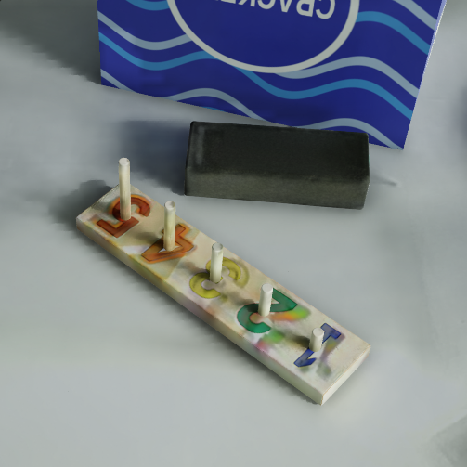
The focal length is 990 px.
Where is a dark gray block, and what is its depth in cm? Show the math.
Location: (290, 166)
Edge pixels: (186, 157), (369, 171)
Span in pixels = √((369 − 186)² + (171 − 157)²) = 184 px
True span ≈ 12.6 cm
Distance = focal length × true span ÷ span in pixels = 990 × 12.6 ÷ 184 = 67.8 cm
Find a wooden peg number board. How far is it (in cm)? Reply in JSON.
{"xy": [262, 319], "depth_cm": 62.9}
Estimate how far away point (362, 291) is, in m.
0.658
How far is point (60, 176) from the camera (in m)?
0.733
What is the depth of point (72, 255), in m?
0.685
